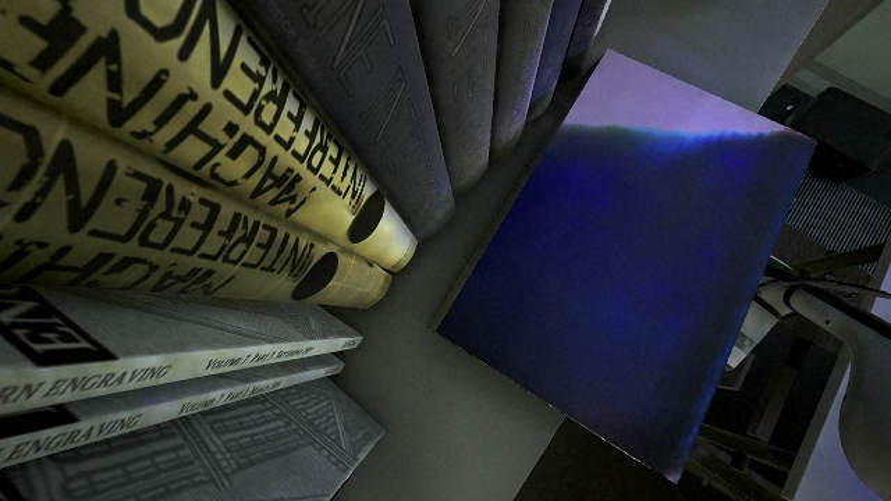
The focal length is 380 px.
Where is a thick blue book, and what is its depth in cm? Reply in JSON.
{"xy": [698, 201], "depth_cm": 23.0}
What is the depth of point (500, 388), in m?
0.234
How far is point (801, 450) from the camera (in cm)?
63.9
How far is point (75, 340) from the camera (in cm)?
7.0
